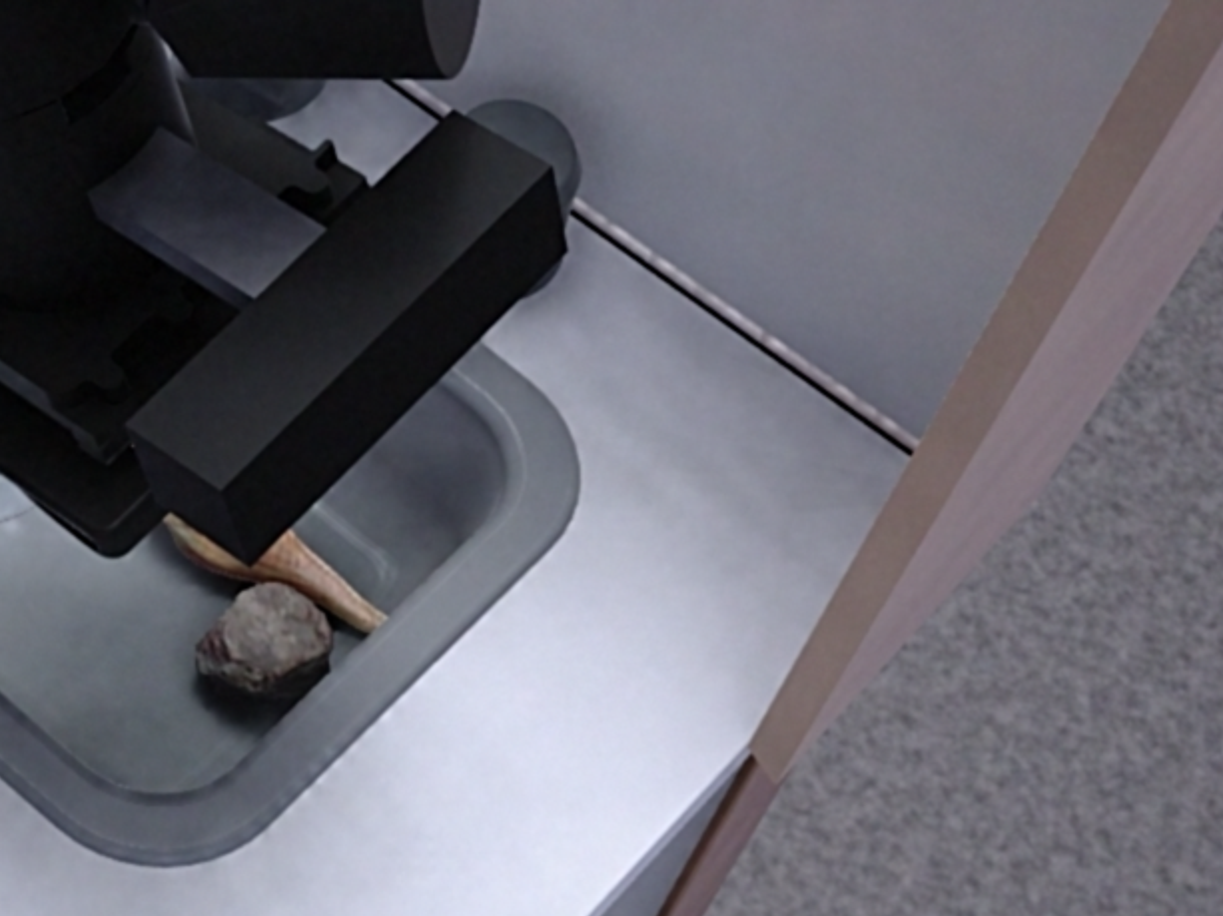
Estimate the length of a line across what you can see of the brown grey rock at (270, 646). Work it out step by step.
Real size ~ 3.4 cm
Endpoints: (223, 694), (313, 604)
Size in pixels = sqrt((313 - 223)**2 + (694 - 604)**2) = 127 px
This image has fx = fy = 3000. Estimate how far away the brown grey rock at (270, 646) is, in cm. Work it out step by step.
Depth = focal length * real size / size in pixels = 3000 * 3.4 / 127 = 80.3 cm
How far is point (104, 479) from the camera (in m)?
0.605
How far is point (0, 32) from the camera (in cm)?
53.5
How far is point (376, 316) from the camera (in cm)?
54.4
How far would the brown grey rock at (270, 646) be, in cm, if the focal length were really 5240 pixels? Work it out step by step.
Depth = focal length * real size / size in pixels = 5240 * 3.4 / 127 = 140.3 cm
